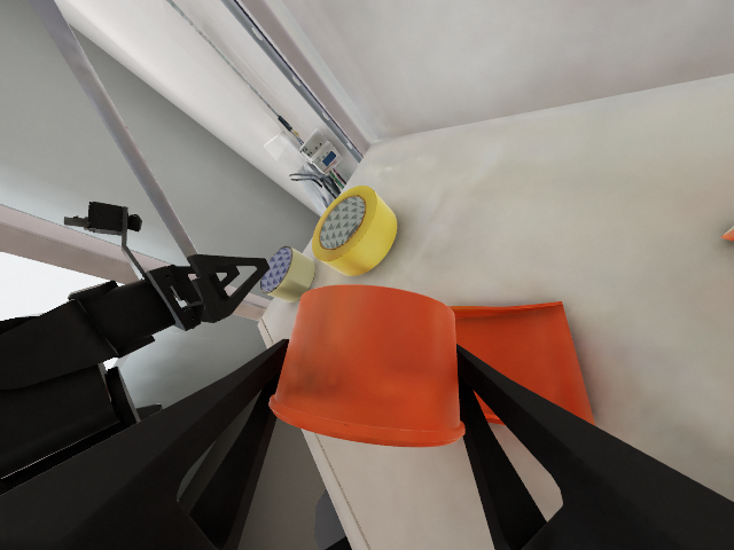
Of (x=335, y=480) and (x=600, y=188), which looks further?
(x=335, y=480)

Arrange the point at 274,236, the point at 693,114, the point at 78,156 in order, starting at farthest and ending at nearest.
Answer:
the point at 274,236, the point at 78,156, the point at 693,114

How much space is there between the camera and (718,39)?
14.0 centimetres

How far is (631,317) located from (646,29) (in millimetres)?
209

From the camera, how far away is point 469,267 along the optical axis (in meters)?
0.189

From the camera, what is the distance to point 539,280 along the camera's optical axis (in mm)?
153

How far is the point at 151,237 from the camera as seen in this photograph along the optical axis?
4.182 ft

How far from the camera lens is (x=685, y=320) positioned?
0.355 ft

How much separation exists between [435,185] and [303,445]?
1.726 meters

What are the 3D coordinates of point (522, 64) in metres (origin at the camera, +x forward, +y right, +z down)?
(0.206, 0.151, -0.204)

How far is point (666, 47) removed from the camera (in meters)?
0.154

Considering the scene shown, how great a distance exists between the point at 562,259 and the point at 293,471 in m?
1.839

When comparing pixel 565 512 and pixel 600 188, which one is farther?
pixel 600 188

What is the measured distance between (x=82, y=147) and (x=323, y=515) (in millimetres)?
2005

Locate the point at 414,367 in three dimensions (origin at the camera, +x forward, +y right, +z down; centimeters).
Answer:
(6.5, 1.5, 2.8)

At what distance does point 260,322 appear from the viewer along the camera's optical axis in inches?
15.31

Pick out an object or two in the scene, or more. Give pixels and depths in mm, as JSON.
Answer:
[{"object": "orange tape dispenser", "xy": [376, 343], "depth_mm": 65}, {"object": "yellow tape roll", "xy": [374, 245], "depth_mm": 243}, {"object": "white electrical box", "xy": [319, 149], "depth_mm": 522}]

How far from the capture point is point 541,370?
0.411ft
